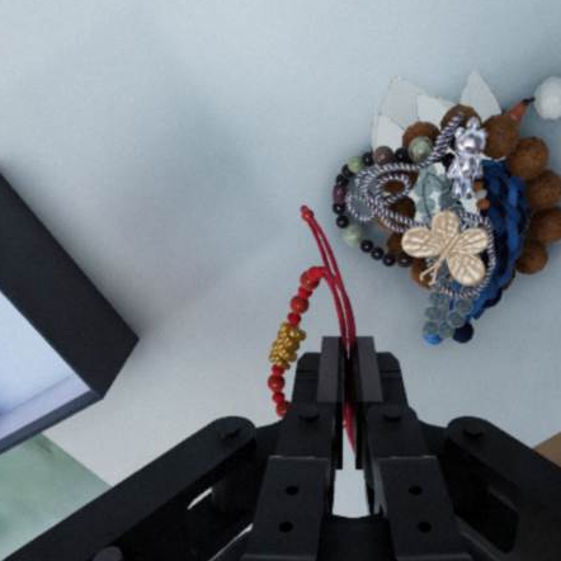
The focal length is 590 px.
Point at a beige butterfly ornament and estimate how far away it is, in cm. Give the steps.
Location: (435, 241)
Endpoints: (402, 247), (486, 247)
Size in pixels = 486 - 402 = 84 px
True size ~ 3.7 cm
Depth = focal length * true size / size in pixels = 590 * 3.7 / 84 = 26.0 cm
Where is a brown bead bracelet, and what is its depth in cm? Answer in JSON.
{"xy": [519, 152], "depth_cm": 26.9}
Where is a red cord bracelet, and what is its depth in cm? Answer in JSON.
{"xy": [276, 383], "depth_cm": 20.4}
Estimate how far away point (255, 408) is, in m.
0.355
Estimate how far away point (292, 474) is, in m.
0.116
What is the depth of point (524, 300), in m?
0.322
